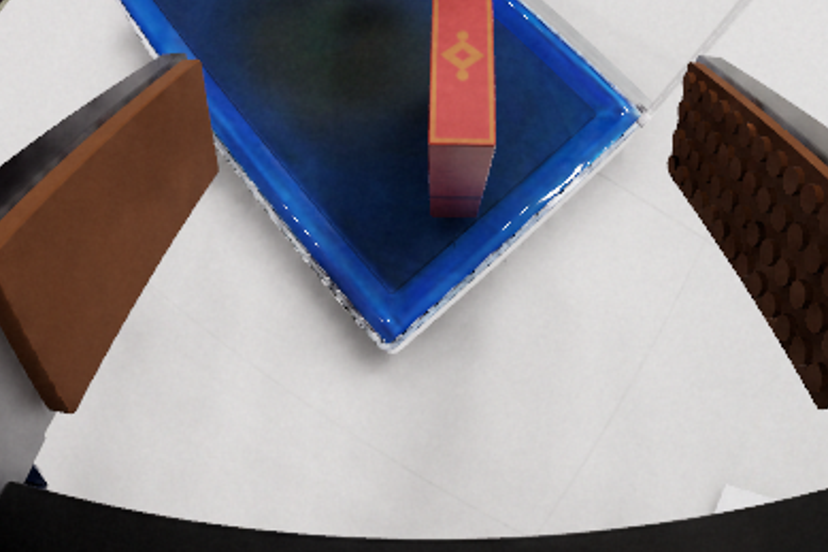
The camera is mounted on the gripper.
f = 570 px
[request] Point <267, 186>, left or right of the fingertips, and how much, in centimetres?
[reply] Left by 4.0 cm
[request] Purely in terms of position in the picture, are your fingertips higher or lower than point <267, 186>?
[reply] Higher
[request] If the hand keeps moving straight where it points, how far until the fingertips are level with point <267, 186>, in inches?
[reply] 0.7 in
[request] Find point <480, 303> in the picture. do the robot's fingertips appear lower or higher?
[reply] Higher
